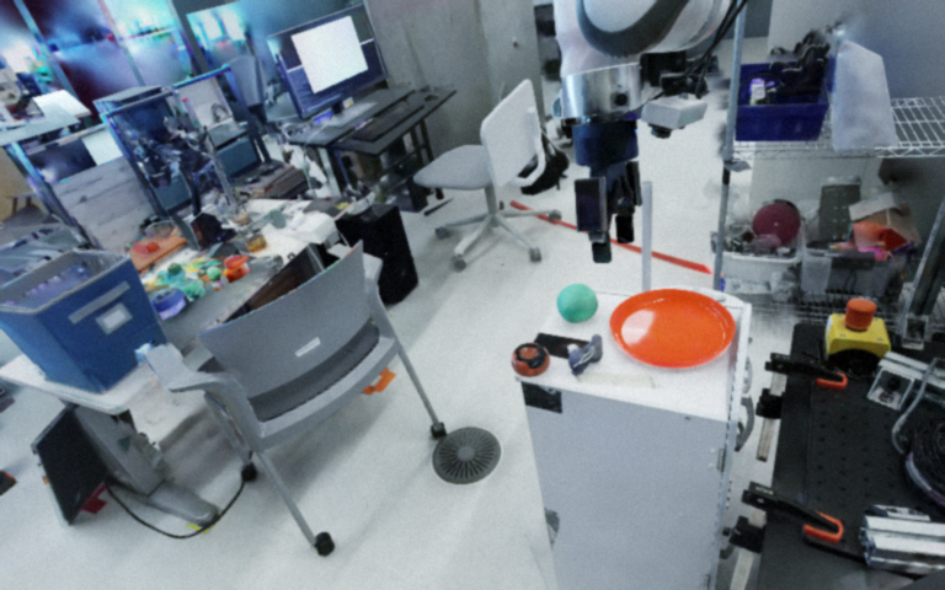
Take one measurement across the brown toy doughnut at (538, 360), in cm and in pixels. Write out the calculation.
Actual span ≈ 5.9 cm
Opposite edges: (510, 360), (550, 360)
Apparent span = 550 − 510 = 40 px
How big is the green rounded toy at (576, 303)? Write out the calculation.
Actual span ≈ 6.6 cm
Opposite edges: (559, 312), (595, 294)
Apparent span = √((595 − 559)² + (312 − 294)²) = 40 px
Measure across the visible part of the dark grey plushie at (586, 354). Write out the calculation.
Actual span ≈ 5.6 cm
Opposite edges: (568, 362), (602, 348)
Apparent span = √((602 − 568)² + (362 − 348)²) = 37 px
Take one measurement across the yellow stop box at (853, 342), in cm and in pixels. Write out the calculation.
Actual span ≈ 10.9 cm
Opposite edges: (853, 298), (853, 368)
Apparent span = 368 − 298 = 70 px
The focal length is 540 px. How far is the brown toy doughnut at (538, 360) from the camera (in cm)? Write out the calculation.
Depth = focal length × actual span / apparent span = 540 × 5.9 / 40 = 79.7 cm
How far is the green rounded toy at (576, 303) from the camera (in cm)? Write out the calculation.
Depth = focal length × actual span / apparent span = 540 × 6.6 / 40 = 89.1 cm
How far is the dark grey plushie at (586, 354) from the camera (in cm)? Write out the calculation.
Depth = focal length × actual span / apparent span = 540 × 5.6 / 37 = 81.7 cm
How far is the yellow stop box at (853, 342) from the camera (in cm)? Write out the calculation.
Depth = focal length × actual span / apparent span = 540 × 10.9 / 70 = 84.1 cm
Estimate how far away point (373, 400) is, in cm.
204.7
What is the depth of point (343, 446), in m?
1.88
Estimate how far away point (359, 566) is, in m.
1.50
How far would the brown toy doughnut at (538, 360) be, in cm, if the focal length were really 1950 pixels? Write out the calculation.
Depth = focal length × actual span / apparent span = 1950 × 5.9 / 40 = 287.6 cm
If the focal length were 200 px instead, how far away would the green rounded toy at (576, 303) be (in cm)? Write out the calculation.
Depth = focal length × actual span / apparent span = 200 × 6.6 / 40 = 33.0 cm
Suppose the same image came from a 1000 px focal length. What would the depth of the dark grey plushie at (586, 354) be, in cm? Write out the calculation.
Depth = focal length × actual span / apparent span = 1000 × 5.6 / 37 = 151.4 cm
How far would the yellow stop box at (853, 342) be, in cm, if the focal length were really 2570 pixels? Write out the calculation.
Depth = focal length × actual span / apparent span = 2570 × 10.9 / 70 = 400.2 cm
